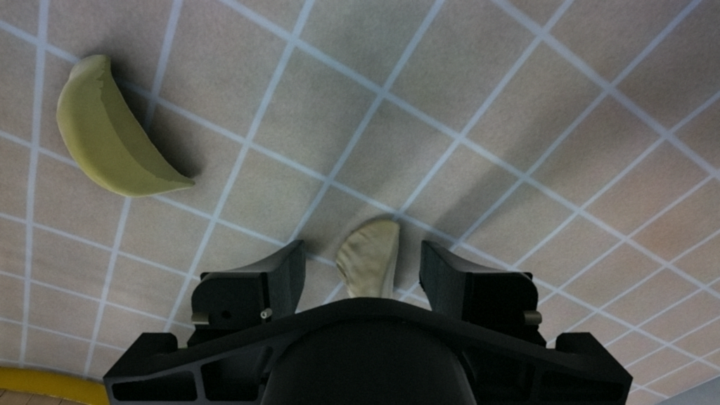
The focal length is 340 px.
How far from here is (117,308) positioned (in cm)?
20.8

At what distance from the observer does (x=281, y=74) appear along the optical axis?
0.131 m

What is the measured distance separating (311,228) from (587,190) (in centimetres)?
13.7

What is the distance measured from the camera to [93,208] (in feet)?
0.542

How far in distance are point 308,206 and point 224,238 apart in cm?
4.9

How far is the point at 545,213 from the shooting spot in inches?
6.80

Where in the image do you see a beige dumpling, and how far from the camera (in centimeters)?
[365, 271], 16.4 centimeters

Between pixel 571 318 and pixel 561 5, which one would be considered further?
pixel 571 318

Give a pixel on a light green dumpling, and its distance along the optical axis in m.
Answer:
(121, 151), 0.127 m

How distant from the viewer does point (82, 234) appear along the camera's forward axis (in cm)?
17.5

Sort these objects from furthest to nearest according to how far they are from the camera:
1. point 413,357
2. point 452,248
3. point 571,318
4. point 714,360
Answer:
1. point 714,360
2. point 571,318
3. point 452,248
4. point 413,357

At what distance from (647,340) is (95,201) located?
0.351 metres

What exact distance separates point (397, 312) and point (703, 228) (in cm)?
19.6

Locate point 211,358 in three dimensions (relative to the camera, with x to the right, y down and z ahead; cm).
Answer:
(-3.9, 4.1, 9.1)

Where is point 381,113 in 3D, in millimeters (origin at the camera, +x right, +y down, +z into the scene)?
(9, -37, 141)

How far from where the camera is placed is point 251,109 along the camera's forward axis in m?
0.139

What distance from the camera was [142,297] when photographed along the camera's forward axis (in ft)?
0.667

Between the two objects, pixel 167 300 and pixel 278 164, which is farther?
pixel 167 300

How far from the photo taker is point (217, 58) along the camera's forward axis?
0.419ft
